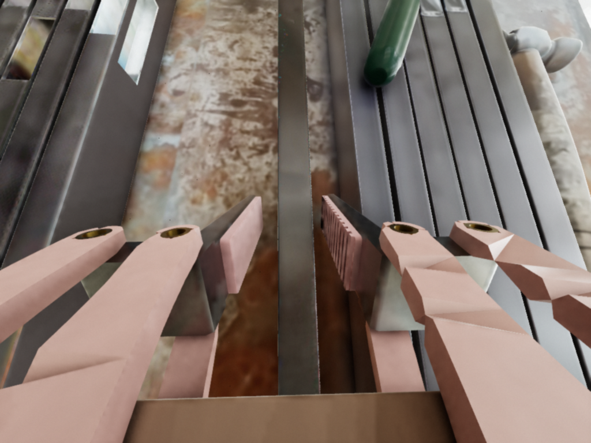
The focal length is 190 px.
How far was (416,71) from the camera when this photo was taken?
0.416 ft

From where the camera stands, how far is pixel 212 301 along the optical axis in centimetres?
4.7

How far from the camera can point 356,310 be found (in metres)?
0.113

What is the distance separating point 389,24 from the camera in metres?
0.108

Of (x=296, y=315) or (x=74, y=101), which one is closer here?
(x=296, y=315)

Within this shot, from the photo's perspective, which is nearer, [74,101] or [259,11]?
[74,101]

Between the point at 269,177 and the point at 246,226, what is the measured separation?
8.3 centimetres

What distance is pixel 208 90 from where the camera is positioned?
0.530 ft

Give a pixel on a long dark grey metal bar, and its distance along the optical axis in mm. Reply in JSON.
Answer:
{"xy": [298, 367], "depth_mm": 82}

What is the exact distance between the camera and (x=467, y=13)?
0.141 m

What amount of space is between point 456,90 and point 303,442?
0.186 metres

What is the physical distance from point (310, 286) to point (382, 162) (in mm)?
82

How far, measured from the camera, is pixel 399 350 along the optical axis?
0.044 m

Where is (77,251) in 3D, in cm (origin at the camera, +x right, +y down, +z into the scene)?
(-4.1, 0.6, 3.4)

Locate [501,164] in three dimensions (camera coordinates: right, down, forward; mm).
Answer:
(125, -35, 113)

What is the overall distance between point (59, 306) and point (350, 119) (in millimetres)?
196

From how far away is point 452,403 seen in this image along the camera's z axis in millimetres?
15

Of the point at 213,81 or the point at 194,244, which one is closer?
the point at 194,244
